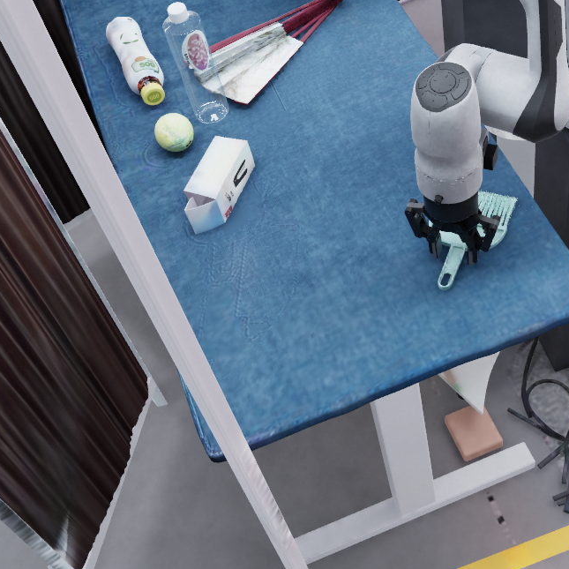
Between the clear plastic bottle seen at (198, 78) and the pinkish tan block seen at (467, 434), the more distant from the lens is the pinkish tan block.
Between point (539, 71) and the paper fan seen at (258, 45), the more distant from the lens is the paper fan seen at (258, 45).
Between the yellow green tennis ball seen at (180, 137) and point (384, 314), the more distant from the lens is the yellow green tennis ball seen at (180, 137).
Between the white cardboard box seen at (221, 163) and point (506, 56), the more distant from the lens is the white cardboard box seen at (221, 163).
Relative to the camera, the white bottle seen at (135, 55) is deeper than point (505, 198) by 0.28 metres.
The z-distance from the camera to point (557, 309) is 1.35 metres.
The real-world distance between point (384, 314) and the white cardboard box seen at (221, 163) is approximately 0.38 metres.
